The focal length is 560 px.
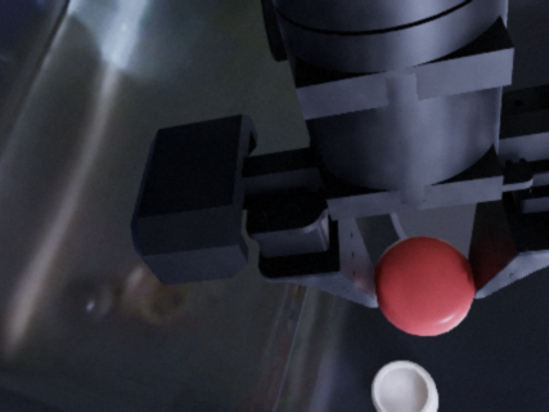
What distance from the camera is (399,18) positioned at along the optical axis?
117 mm

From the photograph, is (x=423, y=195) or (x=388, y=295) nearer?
(x=423, y=195)

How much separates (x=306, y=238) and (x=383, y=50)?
0.265 feet

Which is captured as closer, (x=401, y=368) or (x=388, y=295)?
(x=388, y=295)

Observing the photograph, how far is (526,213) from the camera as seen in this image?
0.603 feet

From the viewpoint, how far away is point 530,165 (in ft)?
0.59

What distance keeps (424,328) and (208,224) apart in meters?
0.11

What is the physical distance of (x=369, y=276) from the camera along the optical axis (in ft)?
0.78

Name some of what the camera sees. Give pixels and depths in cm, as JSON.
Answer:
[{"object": "red-capped container", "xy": [410, 289], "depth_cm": 23.4}]

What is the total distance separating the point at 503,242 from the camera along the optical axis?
190mm

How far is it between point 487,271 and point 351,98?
11.1 centimetres

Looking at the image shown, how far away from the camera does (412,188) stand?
6.17 inches

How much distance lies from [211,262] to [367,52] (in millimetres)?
90

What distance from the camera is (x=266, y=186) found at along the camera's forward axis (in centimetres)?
19.3

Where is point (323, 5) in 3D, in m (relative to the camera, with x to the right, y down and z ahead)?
(0.010, -0.043, 0.119)

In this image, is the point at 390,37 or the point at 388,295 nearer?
the point at 390,37

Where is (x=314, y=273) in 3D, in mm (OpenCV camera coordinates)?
(13, 23, 189)

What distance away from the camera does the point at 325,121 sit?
15.0 centimetres
